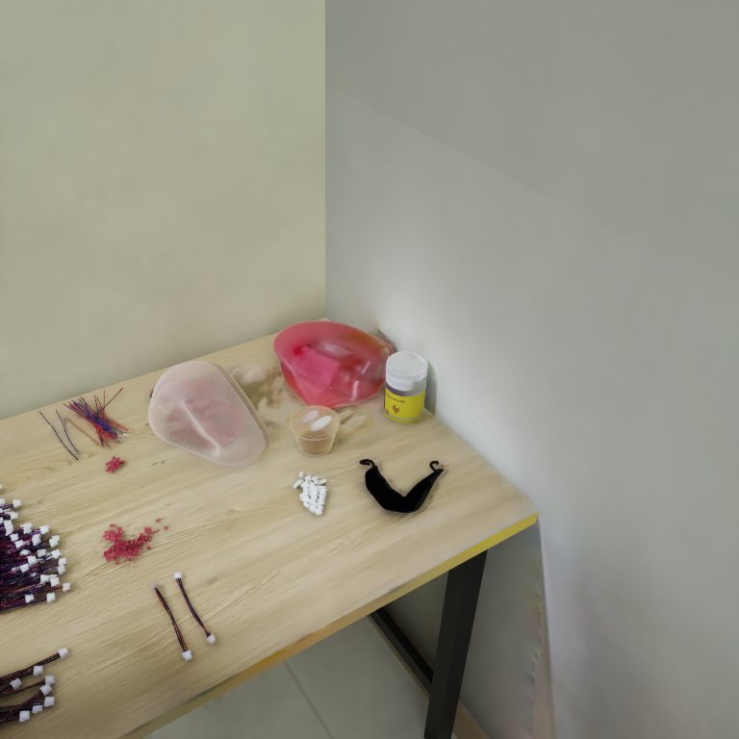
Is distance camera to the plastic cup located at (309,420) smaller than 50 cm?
no
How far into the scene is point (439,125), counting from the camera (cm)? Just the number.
103.3
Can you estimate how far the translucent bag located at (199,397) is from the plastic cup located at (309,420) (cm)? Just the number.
17.5
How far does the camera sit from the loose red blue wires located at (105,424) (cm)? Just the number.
122.4
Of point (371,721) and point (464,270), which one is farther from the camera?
point (371,721)
